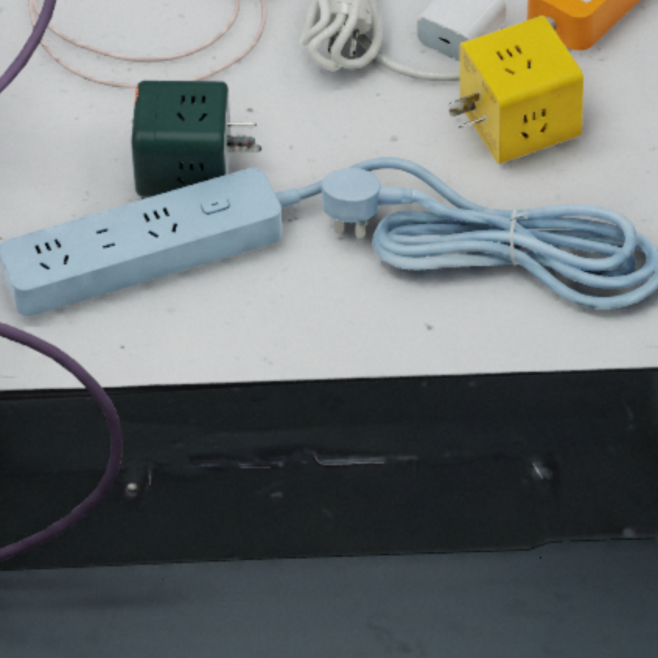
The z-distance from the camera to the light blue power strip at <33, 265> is nine feet.
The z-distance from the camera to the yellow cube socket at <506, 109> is nine feet.
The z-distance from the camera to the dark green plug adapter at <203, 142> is nine feet.
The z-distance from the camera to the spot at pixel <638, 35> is ten feet.
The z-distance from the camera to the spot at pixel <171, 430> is nine feet.
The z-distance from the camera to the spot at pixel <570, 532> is nine feet.
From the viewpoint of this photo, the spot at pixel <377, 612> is nine feet away.
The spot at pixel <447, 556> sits nine feet from the camera.
